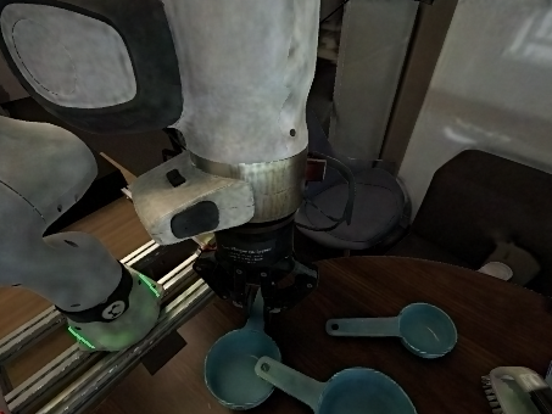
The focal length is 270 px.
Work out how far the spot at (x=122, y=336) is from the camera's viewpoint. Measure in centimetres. 50.0 centimeters
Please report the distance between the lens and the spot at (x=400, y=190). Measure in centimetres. 146.0 centimeters
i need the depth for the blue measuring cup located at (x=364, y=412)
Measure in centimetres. 25.9 centimeters
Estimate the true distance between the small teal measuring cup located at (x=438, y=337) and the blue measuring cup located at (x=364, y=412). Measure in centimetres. 12.7 centimeters
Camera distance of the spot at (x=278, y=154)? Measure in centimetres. 17.2 centimeters
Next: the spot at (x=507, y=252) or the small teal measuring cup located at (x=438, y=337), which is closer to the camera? the small teal measuring cup located at (x=438, y=337)
